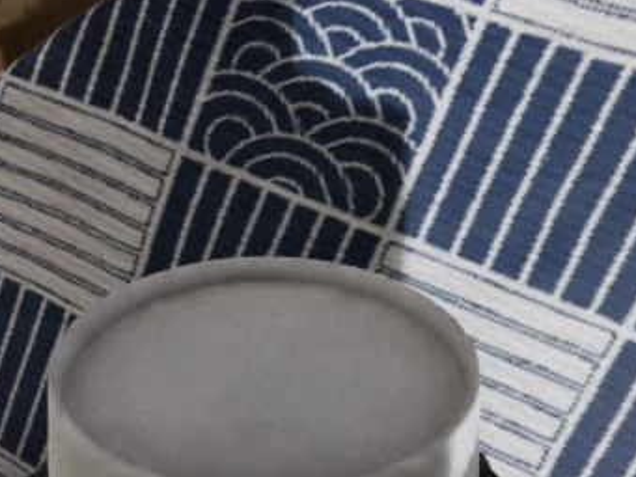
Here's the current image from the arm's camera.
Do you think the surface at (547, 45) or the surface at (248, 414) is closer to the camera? The surface at (248, 414) sits closer.
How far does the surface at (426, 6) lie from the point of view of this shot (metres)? Roughly 0.164 meters from the viewpoint.
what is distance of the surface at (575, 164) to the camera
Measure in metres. Its depth is about 0.164 meters.
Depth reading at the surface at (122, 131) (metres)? 0.189 meters from the camera.
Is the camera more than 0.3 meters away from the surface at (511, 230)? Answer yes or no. no
